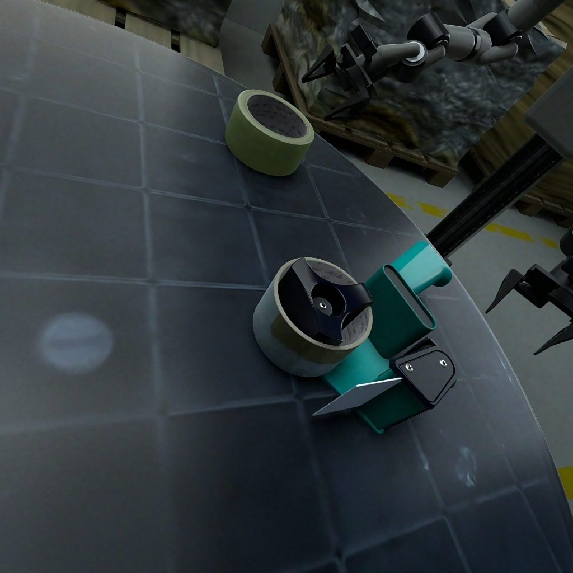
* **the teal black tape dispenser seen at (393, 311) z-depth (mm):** 328
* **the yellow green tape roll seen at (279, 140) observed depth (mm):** 408
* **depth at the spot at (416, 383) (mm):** 262
